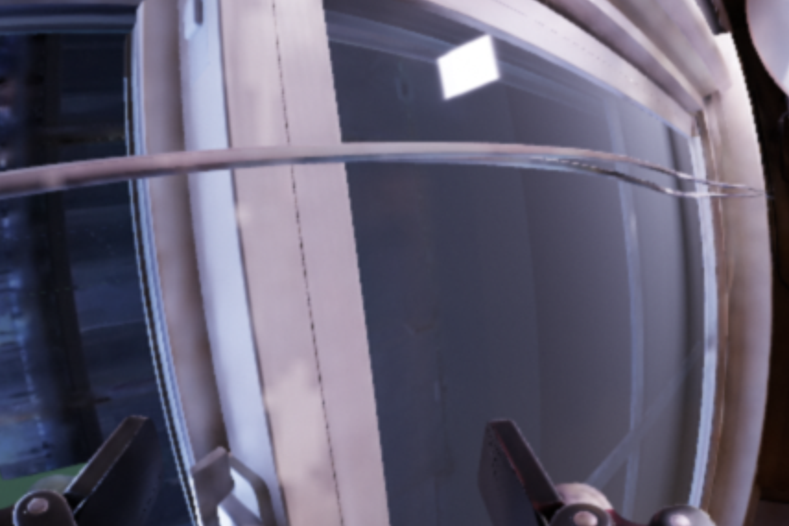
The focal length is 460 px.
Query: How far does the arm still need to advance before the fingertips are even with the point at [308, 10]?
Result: ~13 millimetres
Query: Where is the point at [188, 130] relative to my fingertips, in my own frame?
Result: left: 36 millimetres; up: 83 millimetres; forward: 13 millimetres
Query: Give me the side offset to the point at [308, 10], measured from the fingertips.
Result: left: 2 millimetres
